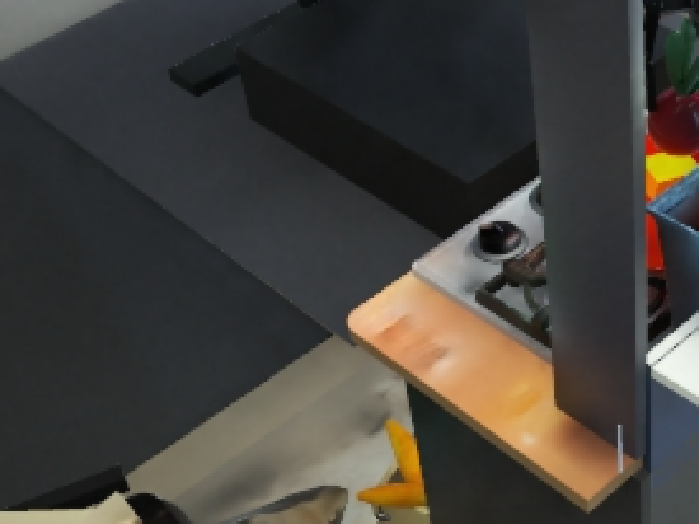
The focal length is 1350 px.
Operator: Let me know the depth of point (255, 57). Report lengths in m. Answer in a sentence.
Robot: The camera is 2.24 meters from point (255, 57).
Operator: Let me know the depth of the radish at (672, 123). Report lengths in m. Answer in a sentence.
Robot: The camera is 1.01 meters from the radish at (672, 123).
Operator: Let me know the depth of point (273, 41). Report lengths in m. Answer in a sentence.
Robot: The camera is 2.27 meters from point (273, 41).
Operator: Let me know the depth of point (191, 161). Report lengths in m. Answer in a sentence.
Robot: The camera is 2.30 meters from point (191, 161).
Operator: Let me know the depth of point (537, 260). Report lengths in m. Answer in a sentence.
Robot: The camera is 1.10 meters from point (537, 260).
